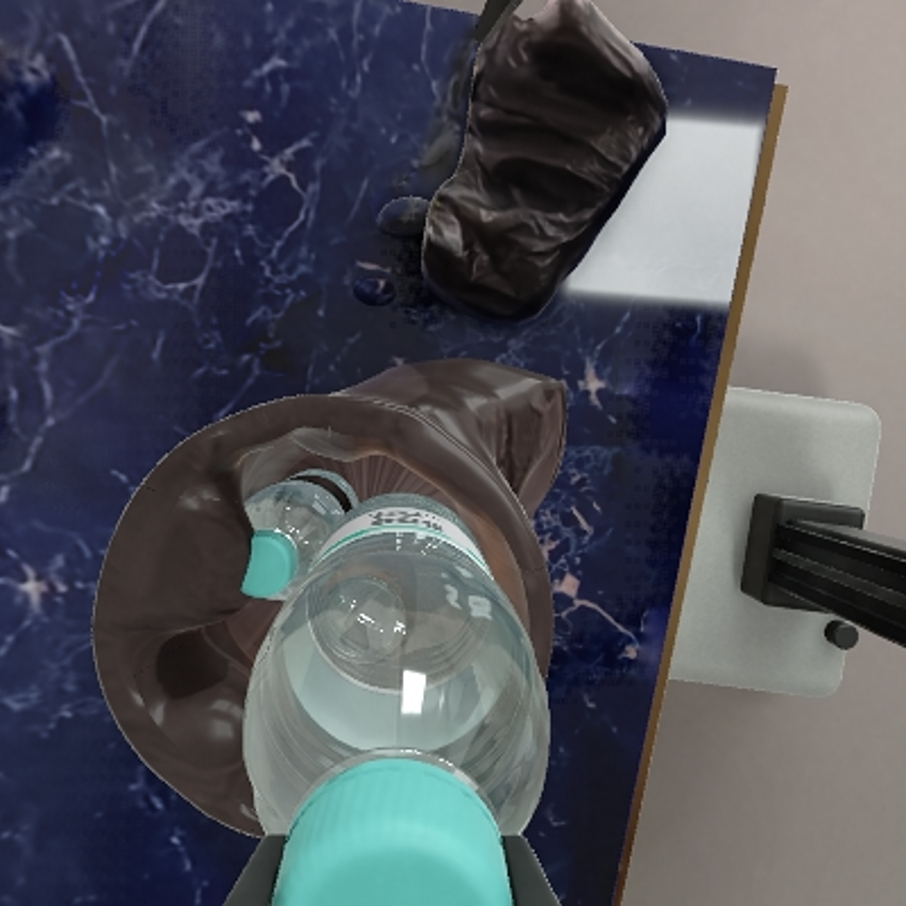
How far is the clear bottle at (381, 662) displaced vertically from the end effector's aim, in the end effector frame, in centimetres?
Answer:
1.3 cm up
The clear bottle at (381, 662), left or right of the fingertips, and how much, in centimetres?
Answer:
0.3 cm to the left
